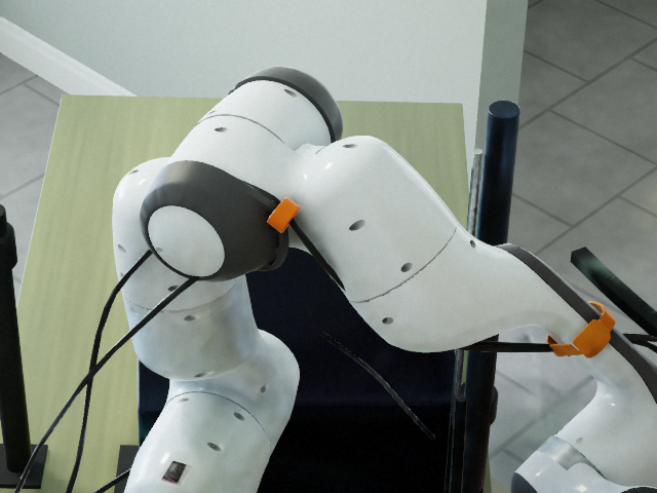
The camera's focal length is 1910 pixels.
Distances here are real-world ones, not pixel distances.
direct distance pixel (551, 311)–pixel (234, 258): 0.27 m
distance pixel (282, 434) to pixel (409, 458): 0.15 m
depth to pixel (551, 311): 1.57 m
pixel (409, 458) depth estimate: 2.17 m
